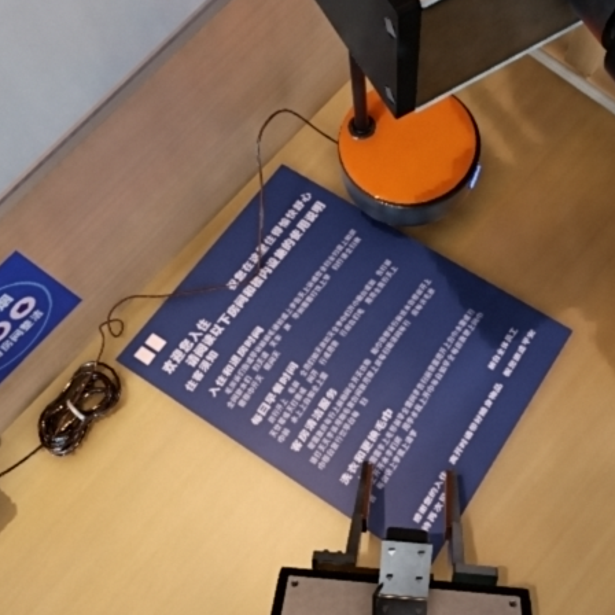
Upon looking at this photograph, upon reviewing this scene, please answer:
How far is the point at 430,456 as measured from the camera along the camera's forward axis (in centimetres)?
51.3

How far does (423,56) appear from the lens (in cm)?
18.2

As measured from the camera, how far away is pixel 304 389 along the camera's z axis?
0.54 metres

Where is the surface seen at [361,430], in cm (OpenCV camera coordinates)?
(4.0, 9.1, 52.5)

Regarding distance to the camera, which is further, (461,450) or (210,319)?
(210,319)

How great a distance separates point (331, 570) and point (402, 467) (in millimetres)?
127

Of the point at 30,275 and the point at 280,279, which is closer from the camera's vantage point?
the point at 30,275

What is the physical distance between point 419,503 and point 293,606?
0.497 ft

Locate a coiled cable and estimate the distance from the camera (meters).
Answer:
[102, 407], 0.541 meters

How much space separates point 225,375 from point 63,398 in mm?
123

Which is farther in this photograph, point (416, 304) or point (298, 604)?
point (416, 304)

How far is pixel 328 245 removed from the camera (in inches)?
22.53

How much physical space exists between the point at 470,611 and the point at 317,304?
261 mm

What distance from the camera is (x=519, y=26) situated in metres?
0.19

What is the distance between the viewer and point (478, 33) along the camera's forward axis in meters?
0.18

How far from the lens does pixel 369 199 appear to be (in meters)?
0.52

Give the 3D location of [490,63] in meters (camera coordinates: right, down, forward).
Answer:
(0.052, -0.068, 0.201)

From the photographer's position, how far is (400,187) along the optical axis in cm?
51.3
